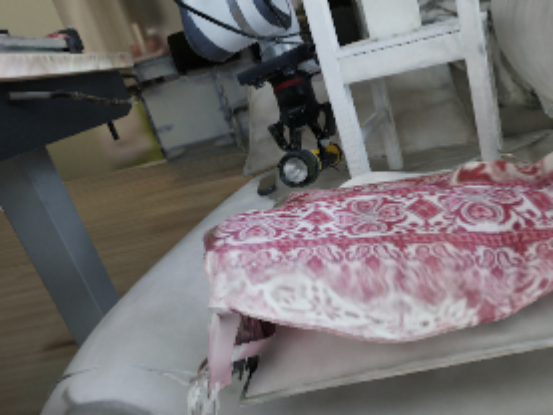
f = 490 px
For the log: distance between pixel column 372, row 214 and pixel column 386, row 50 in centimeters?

~46.3 cm

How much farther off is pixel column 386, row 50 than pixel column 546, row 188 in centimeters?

~39.6 cm

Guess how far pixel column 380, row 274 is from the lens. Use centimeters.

~34.2 cm

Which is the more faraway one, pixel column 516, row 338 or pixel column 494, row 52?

pixel column 494, row 52

